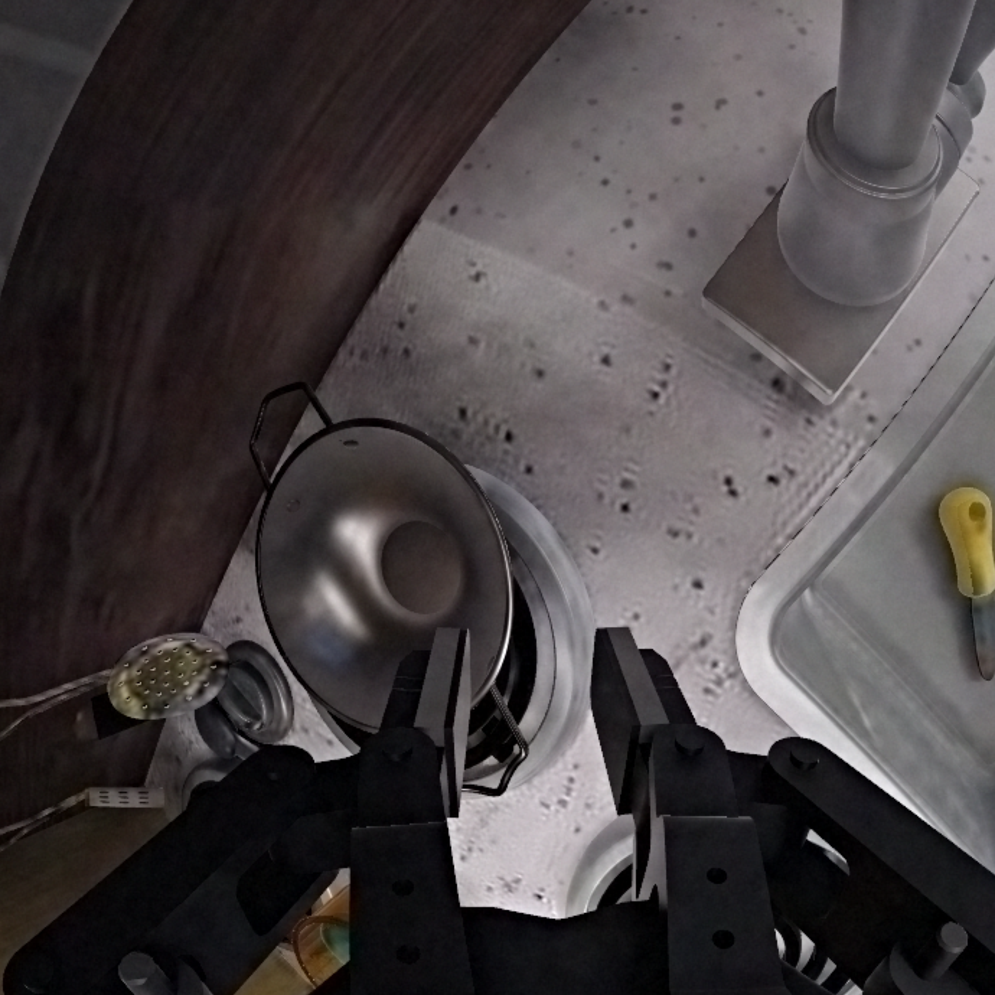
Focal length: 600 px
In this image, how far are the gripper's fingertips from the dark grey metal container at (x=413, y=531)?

8.8 cm

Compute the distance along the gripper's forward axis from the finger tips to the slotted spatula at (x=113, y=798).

5.0 cm

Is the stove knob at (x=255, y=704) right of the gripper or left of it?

left

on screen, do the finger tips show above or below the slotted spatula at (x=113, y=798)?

above

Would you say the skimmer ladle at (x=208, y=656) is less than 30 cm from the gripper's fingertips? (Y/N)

Y

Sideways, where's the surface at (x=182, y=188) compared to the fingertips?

9.3 cm left

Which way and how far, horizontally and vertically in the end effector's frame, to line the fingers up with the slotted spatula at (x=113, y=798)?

18.2 cm left, 11.1 cm down

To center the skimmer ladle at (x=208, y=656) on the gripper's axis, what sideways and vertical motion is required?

11.2 cm left, 3.5 cm down

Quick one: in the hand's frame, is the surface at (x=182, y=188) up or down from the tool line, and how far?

11.7 cm up

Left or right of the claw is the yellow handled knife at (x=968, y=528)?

right

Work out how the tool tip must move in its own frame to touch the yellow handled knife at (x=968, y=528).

16.9 cm right, 1.5 cm up, 5.9 cm forward

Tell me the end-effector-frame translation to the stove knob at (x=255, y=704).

12.4 cm left, 9.4 cm down, 11.0 cm forward

